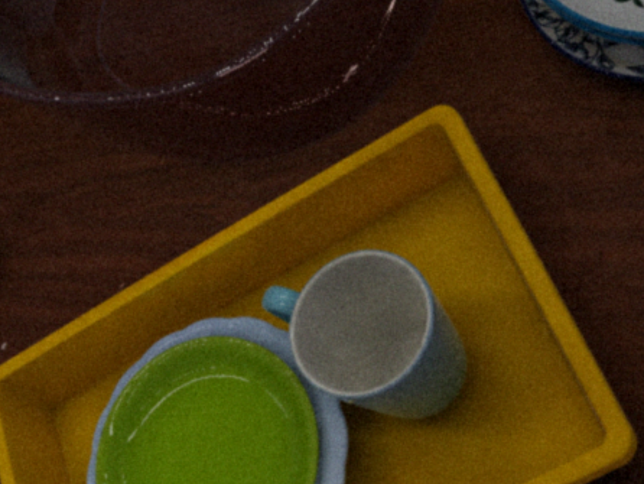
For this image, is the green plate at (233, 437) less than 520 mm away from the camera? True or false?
false

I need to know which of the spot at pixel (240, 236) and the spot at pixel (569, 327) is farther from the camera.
the spot at pixel (240, 236)

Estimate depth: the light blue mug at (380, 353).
781 mm

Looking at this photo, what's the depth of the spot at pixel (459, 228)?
805 mm

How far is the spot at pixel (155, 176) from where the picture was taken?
934 mm

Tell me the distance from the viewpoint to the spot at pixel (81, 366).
859 mm

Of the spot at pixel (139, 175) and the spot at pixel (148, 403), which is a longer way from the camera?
the spot at pixel (139, 175)

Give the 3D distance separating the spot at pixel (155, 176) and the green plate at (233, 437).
235 mm

